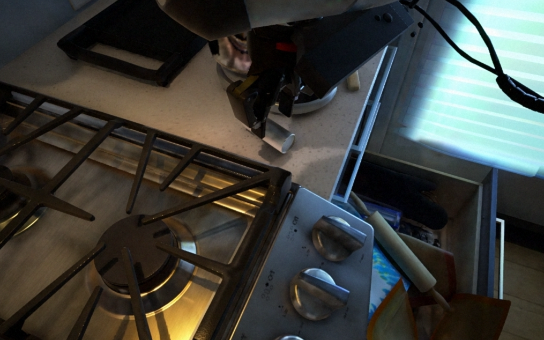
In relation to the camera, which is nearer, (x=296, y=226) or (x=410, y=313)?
(x=296, y=226)

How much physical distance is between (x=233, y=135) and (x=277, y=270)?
234 millimetres

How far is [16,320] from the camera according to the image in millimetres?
331

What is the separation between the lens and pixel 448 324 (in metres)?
1.010

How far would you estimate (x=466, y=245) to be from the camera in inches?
44.26

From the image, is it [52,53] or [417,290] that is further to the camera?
[417,290]

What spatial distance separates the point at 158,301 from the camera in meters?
0.412

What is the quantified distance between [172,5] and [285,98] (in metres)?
0.305

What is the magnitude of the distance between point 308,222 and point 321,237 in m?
0.029

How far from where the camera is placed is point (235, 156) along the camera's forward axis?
452 mm

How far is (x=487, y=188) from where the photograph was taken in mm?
1134

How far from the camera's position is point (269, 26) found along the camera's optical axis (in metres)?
0.337

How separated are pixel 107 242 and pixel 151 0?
1.844 feet

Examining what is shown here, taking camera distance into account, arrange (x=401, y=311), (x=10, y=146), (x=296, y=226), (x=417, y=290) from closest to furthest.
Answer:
1. (x=296, y=226)
2. (x=10, y=146)
3. (x=401, y=311)
4. (x=417, y=290)

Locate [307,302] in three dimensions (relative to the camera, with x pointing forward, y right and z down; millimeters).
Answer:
(353, 35, 130)

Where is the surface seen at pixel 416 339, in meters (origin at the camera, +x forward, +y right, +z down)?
(1.057, 0.426, 0.500)

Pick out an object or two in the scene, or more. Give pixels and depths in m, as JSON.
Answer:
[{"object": "dark oven mitt", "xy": [408, 193], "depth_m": 1.190}, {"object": "black tray", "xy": [146, 28], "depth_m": 0.692}, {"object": "small silver cylinder", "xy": [275, 137], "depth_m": 0.497}, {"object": "rolling pin", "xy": [401, 249], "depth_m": 1.064}, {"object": "range knob", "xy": [307, 298], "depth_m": 0.354}]

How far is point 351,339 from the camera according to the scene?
36.4cm
